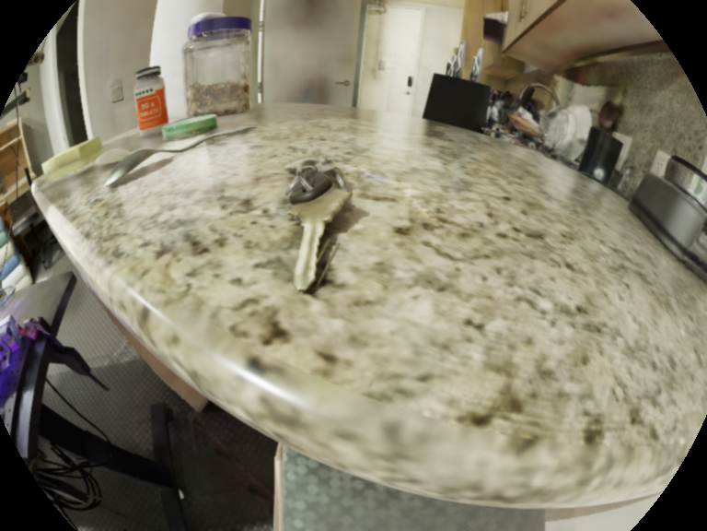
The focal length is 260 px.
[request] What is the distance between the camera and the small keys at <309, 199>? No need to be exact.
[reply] 4 inches
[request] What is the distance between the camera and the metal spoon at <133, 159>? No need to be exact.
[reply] 5 inches
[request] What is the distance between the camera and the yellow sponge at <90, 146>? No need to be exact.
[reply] 10 inches
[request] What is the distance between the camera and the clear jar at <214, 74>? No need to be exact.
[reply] 11 inches
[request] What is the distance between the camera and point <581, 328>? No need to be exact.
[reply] 3 inches
